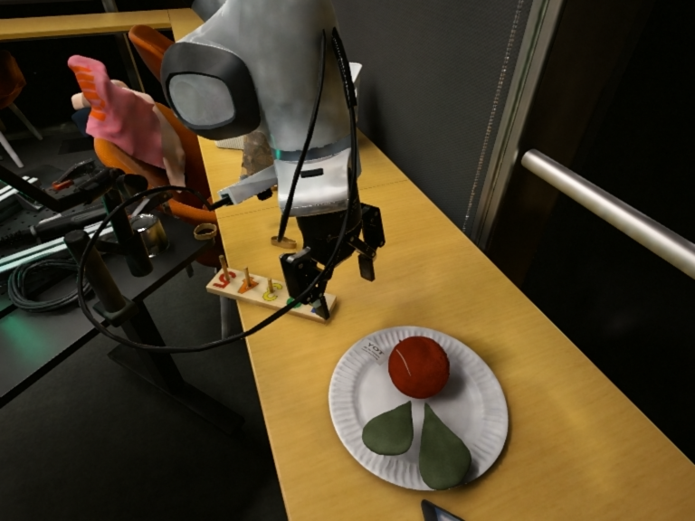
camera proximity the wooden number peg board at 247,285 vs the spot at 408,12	the wooden number peg board at 247,285
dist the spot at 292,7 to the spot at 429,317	18.3 in
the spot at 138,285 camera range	26.4 in
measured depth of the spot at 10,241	28.5 in
